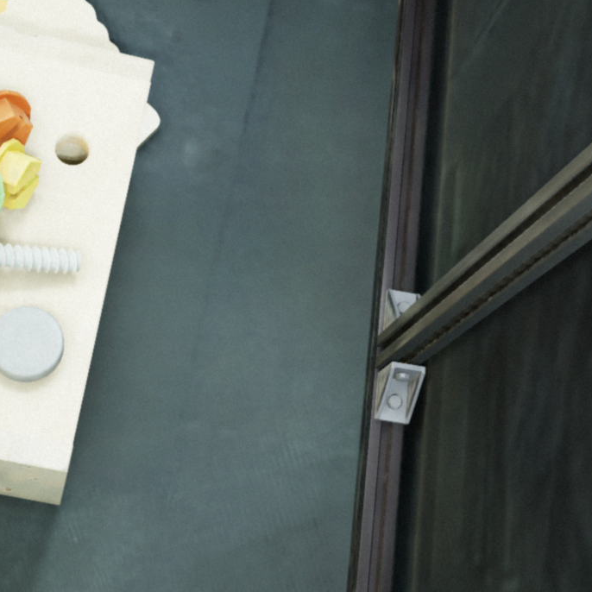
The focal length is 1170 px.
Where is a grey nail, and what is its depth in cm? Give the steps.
Location: (34, 335)
Edge pixels: (26, 306), (26, 382)
Apparent span = 382 - 306 = 76 px
Physical span ≈ 3.3 cm
Depth = focal length · physical span / apparent span = 1170 · 3.3 / 76 = 50.8 cm
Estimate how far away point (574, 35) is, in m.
0.52
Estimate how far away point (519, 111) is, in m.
0.58
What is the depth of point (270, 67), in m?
0.73
